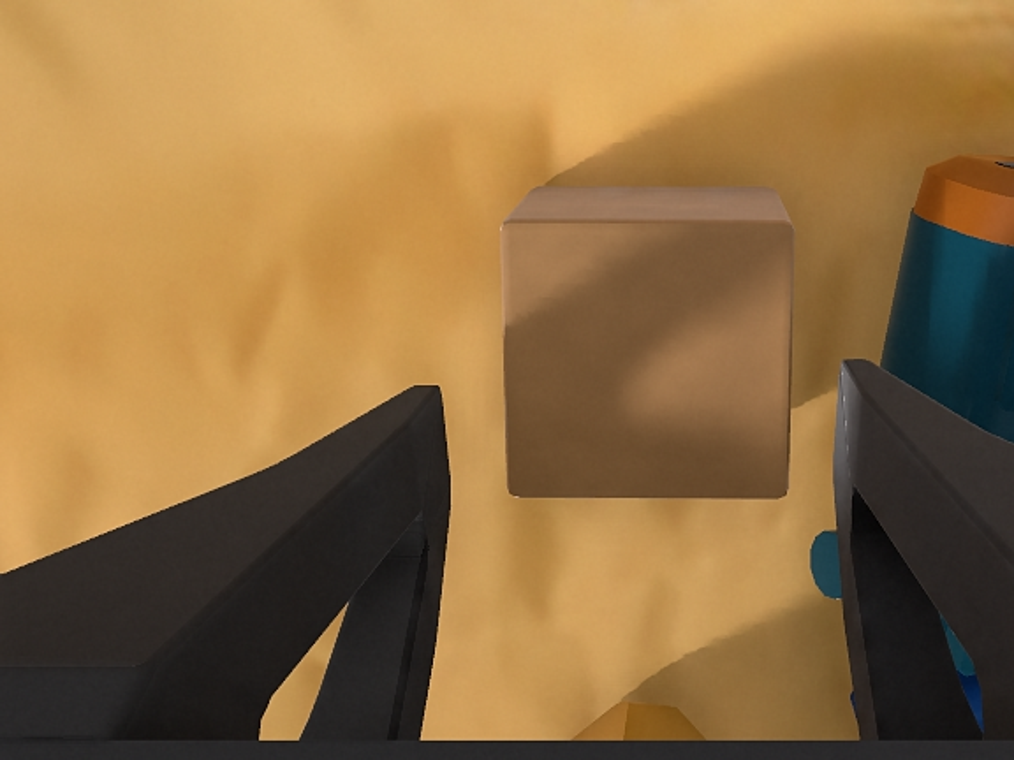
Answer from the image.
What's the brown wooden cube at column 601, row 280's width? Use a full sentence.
To grasp the brown wooden cube at column 601, row 280, the gripper must open about 3.0 centimeters.

